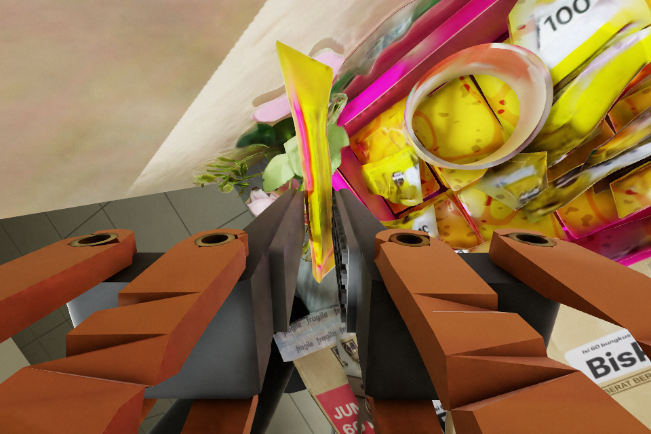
The three-part move needed to put the fingertips on the tape roll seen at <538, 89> is 0.14m right, 0.06m up and 0.07m forward.
Aiming the end effector at the pink flower spray seen at <286, 163> requires, in the camera image, a move up.
To center on the pink flower spray seen at <286, 163>, the arm must translate left.
Relative to the camera, the snack pack seen at <405, 179> sits at a depth of 0.23m.
By my estimate, the wrapped snack pack seen at <640, 187> is 0.18m from the camera.
To reach the wrapped snack pack seen at <640, 187>, the hand has to go right.
